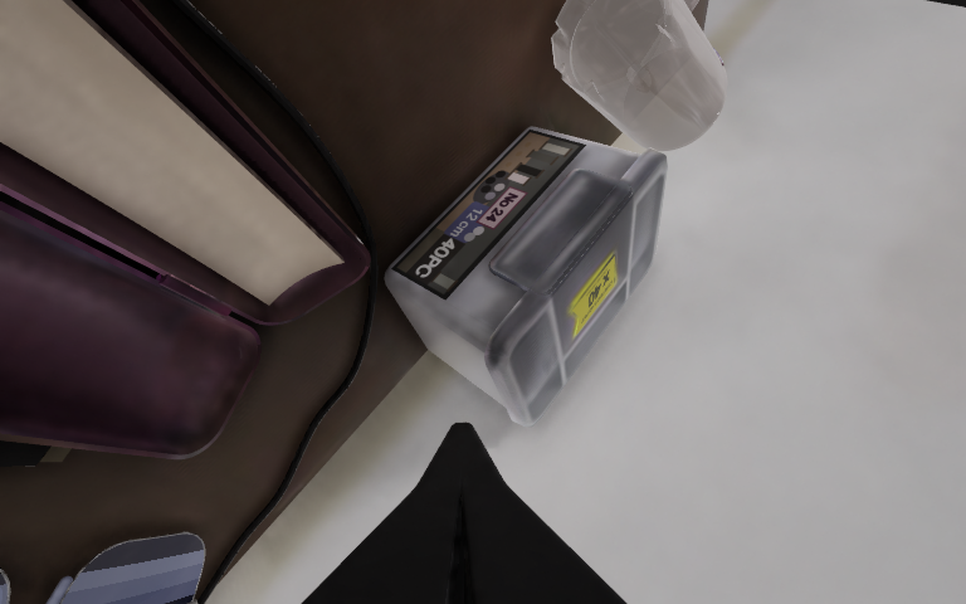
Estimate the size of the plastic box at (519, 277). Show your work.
Physical size ≈ 14.4 cm
Endpoints: (447, 363), (627, 151)
Size in the image = sqrt((627 - 447)^2 + (363 - 151)^2) = 278 px
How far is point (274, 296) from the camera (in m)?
0.18
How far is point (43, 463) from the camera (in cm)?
15.0
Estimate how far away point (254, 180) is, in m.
0.14
